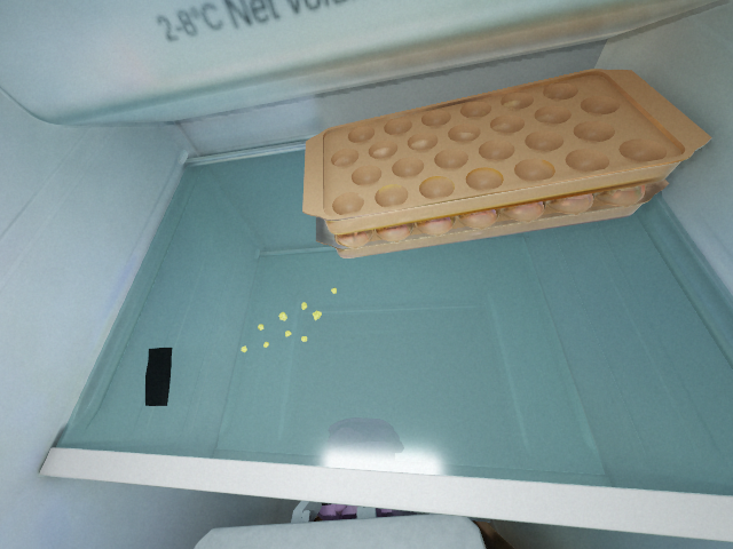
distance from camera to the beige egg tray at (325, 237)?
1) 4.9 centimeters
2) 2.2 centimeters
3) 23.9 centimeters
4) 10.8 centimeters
3
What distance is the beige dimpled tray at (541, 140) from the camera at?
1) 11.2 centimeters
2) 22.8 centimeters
2
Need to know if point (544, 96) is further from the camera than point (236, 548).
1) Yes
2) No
1
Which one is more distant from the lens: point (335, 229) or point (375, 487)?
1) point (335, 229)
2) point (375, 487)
1
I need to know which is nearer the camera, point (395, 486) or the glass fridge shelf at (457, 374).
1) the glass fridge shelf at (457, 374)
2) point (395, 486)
2
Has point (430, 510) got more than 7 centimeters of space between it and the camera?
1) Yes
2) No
1
